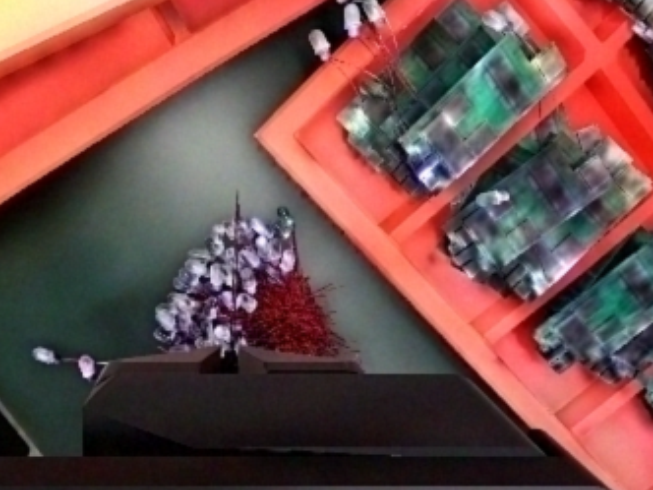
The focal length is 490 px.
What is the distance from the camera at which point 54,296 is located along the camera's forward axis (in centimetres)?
23.1

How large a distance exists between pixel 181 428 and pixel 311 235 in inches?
7.53

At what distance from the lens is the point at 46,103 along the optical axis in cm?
20.9

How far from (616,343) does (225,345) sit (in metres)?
0.205

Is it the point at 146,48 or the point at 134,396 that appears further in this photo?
the point at 146,48

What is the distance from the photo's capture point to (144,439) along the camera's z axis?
76 millimetres

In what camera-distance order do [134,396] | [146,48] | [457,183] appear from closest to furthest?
[134,396]
[146,48]
[457,183]

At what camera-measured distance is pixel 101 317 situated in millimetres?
240

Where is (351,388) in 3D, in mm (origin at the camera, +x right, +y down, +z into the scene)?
(3, 25, 91)

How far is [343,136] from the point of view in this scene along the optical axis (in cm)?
25.6

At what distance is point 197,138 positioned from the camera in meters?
0.239

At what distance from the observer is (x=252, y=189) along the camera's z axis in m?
0.252

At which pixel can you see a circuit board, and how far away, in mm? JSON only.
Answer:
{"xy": [618, 290], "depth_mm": 280}

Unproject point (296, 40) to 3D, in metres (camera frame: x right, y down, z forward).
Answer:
(-0.018, -0.104, 0.245)

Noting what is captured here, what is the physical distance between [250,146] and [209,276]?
7.1 cm

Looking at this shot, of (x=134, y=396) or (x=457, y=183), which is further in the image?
(x=457, y=183)

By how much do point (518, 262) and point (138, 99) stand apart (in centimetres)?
20.6

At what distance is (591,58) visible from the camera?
27.0cm
